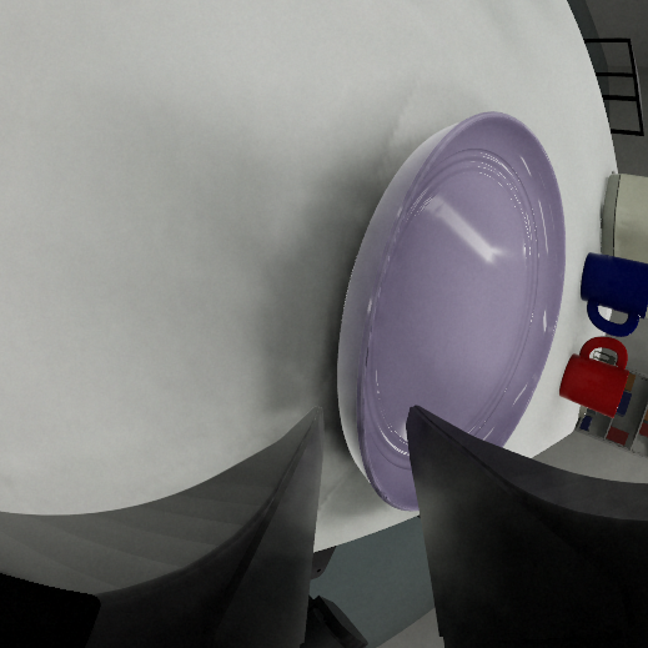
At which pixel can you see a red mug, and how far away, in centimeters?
[579,375], 36.6 centimeters

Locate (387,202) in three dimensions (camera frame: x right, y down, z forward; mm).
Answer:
(18, -35, 93)

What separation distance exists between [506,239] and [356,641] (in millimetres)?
275

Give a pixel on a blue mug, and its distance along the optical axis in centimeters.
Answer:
[602, 284], 31.5 centimeters

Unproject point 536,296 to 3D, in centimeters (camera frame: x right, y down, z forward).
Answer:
(15.0, -2.0, 20.7)

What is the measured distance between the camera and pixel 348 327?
9.6 centimetres

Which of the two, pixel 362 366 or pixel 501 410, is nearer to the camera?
pixel 362 366

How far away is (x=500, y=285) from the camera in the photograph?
17.6cm

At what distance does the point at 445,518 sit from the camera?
0.208 ft

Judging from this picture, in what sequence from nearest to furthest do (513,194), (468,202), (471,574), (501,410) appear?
1. (471,574)
2. (468,202)
3. (513,194)
4. (501,410)

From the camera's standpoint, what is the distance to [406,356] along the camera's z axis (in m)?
0.137

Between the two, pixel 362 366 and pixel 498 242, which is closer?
pixel 362 366

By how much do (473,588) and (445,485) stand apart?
0.97 inches

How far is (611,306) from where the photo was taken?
1.047 ft

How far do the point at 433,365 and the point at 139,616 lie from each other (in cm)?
15.3

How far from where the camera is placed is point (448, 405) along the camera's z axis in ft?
0.565

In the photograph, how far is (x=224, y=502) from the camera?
3.7cm

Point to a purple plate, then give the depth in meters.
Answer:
[488, 257], 0.161 meters

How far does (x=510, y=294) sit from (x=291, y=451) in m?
0.181

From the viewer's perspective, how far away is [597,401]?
1.125 feet
